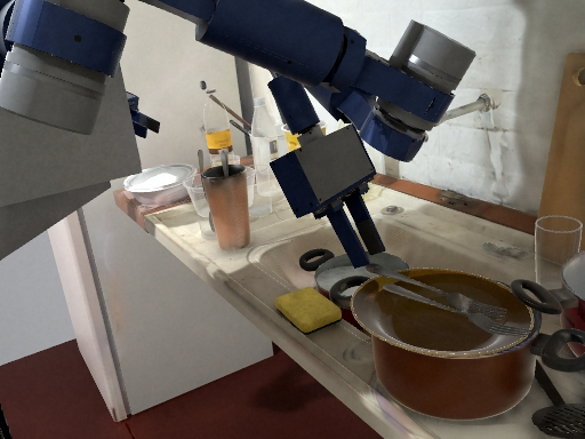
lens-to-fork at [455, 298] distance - 29.9 in
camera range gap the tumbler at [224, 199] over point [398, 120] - 23.6 in
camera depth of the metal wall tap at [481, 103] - 44.4 in
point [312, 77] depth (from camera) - 20.1 in
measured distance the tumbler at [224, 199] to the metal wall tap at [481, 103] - 21.1 in
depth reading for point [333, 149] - 31.5 in
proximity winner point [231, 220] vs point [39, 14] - point [39, 14]
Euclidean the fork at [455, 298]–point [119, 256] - 53.1 in
